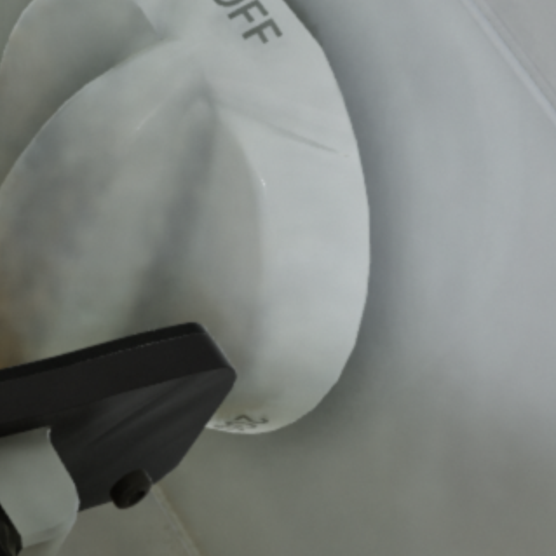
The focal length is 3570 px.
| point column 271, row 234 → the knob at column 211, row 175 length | 10 mm |
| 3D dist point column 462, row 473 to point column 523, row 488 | 10 mm |
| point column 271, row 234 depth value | 395 mm |
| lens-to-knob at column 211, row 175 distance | 399 mm |
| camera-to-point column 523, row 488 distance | 402 mm |
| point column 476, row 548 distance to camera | 410 mm |
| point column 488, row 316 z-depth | 401 mm |
